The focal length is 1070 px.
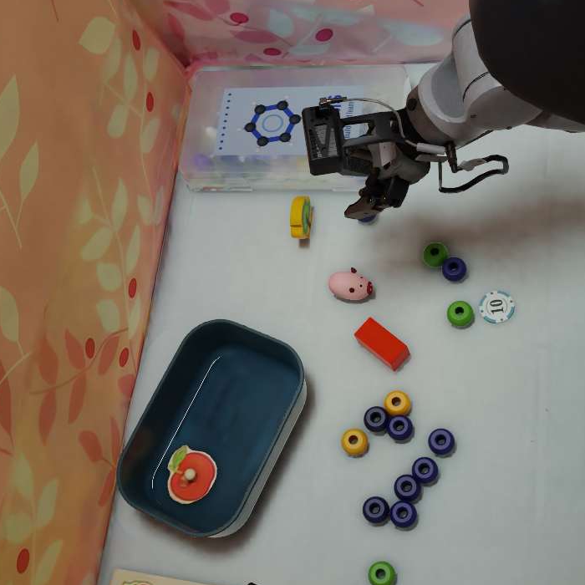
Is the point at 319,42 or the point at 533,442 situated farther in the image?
the point at 319,42

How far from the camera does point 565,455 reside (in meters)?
1.187

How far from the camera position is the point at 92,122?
1183 millimetres

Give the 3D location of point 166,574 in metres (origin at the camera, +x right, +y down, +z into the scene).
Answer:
(-0.146, 0.328, 1.241)

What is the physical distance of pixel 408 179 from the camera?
1103 millimetres

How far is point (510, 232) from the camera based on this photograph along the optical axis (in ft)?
4.281

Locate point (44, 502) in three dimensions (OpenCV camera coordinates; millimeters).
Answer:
(-255, 216, 1098)

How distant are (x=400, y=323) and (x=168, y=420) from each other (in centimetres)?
30.5

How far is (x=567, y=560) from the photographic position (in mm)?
1143

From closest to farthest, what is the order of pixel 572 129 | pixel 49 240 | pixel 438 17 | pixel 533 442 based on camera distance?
pixel 572 129 → pixel 49 240 → pixel 533 442 → pixel 438 17

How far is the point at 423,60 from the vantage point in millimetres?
1433

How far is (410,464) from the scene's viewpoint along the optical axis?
122.4cm

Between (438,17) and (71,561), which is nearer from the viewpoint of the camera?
(71,561)

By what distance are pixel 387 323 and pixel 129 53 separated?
0.444m

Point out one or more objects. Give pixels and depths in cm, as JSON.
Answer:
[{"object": "white poker chip", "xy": [501, 312], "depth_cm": 126.5}, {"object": "pink toy pig", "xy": [337, 284], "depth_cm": 130.0}, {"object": "dark blue container", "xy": [225, 384], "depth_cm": 131.4}, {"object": "dark blue bead", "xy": [413, 517], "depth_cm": 118.3}]

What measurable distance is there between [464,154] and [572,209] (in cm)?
15.6

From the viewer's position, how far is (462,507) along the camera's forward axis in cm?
119.1

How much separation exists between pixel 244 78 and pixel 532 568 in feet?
2.359
